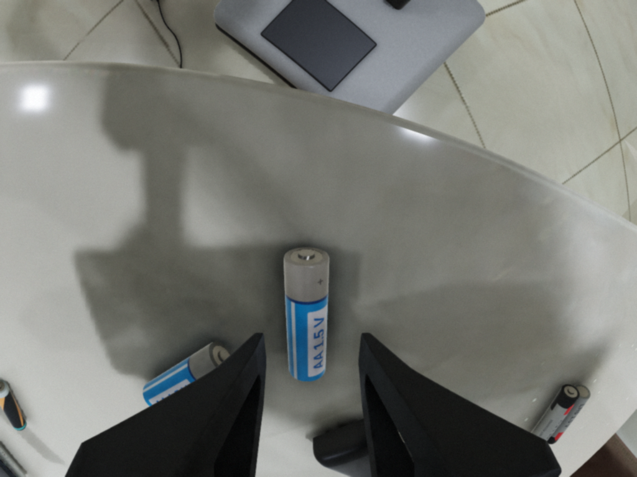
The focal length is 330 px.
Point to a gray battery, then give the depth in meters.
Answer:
[564,403], 0.140 meters

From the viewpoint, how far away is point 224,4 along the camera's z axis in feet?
1.847

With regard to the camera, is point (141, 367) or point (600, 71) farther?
point (600, 71)

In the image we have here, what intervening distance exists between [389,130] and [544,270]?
0.090 metres

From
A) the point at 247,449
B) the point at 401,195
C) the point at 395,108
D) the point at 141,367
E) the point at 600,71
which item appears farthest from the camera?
the point at 600,71

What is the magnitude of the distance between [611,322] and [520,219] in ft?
0.366

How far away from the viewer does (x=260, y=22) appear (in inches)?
22.95

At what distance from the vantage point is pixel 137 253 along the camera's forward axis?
10.7 centimetres

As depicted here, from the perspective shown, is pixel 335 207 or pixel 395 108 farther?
pixel 395 108

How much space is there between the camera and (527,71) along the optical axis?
786 mm

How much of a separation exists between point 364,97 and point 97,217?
65.1 cm

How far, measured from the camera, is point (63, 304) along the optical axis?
116mm

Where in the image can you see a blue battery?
(308, 307)

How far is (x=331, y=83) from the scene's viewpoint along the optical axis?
2.083 ft

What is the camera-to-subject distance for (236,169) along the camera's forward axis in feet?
0.320

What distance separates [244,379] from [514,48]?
110.3 cm

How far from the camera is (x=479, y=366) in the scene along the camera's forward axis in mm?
135

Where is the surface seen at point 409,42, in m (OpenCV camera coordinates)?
(0.195, -0.423, 0.606)

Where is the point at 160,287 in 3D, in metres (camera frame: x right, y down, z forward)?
(-0.059, 0.019, 0.113)
